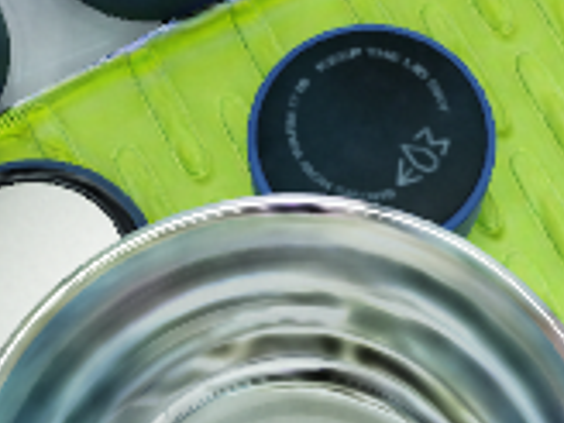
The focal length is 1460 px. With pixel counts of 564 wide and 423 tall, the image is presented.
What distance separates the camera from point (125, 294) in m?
0.122

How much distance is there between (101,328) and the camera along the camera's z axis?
0.400 ft

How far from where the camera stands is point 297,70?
373mm

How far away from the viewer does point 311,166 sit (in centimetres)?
36.5

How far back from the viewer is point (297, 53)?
0.376m

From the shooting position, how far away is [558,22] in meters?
0.406

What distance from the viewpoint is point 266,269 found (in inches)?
4.89

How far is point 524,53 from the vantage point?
405mm

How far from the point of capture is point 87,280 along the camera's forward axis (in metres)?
0.114
